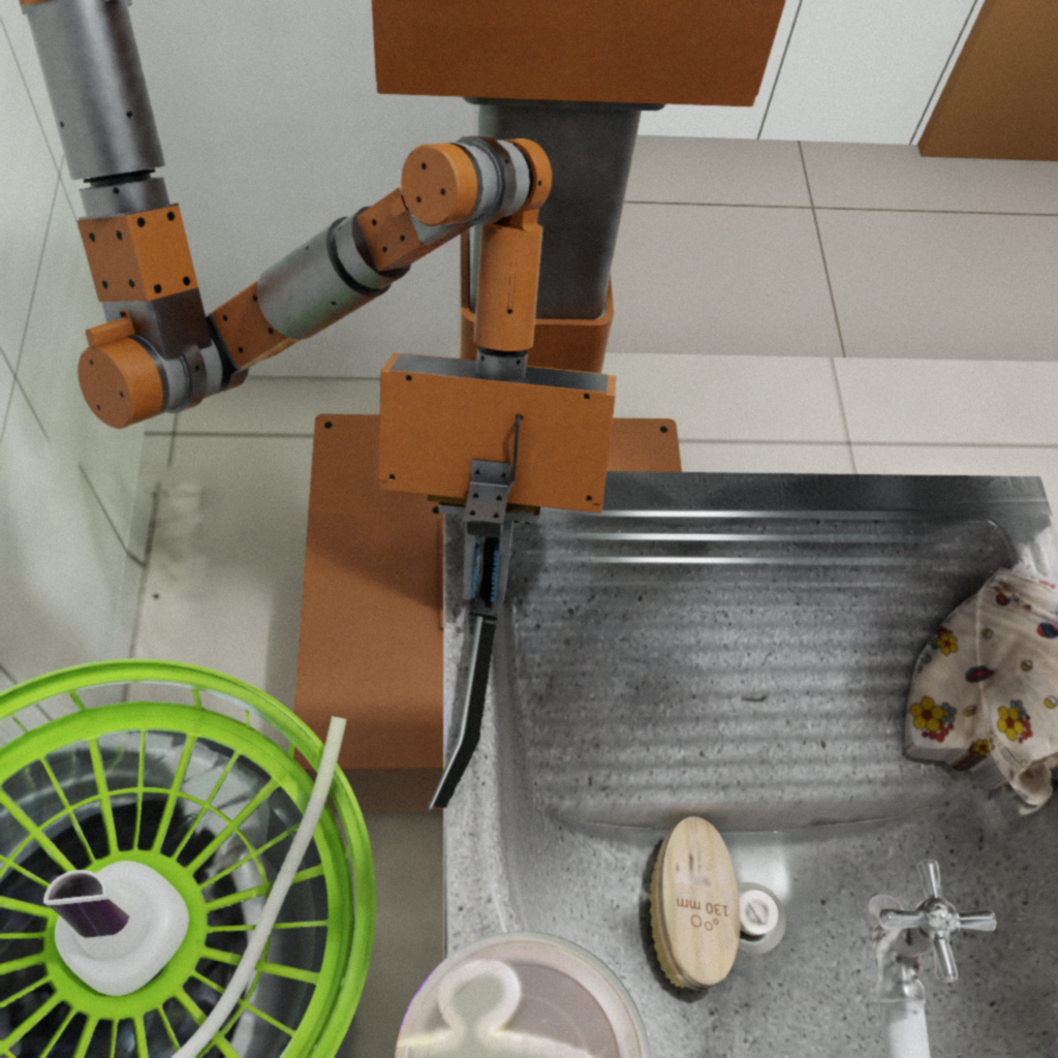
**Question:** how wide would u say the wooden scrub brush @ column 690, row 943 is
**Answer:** 71 mm

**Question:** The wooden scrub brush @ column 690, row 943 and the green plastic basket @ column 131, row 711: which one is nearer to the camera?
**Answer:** the wooden scrub brush

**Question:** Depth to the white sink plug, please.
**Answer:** 939 mm

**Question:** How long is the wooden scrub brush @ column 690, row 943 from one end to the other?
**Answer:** 136 mm

